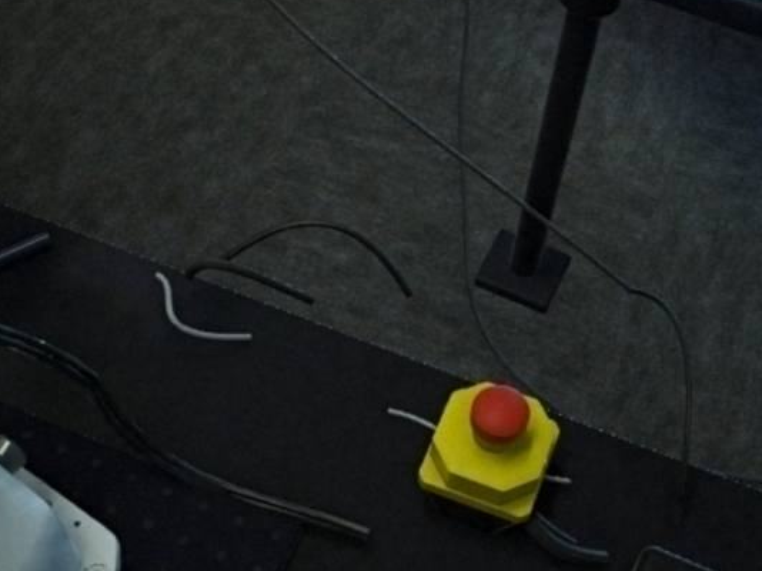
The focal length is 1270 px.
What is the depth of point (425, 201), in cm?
207.4
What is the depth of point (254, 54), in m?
2.220
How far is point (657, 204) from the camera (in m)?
2.133
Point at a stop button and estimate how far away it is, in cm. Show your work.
Location: (483, 490)
Endpoints: (433, 435), (543, 476)
Span in the image = √((543 - 433)² + (476 - 435)²) = 117 px
Real span ≈ 7.4 cm
Depth = focal length · real span / span in the image = 1270 · 7.4 / 117 = 80.3 cm
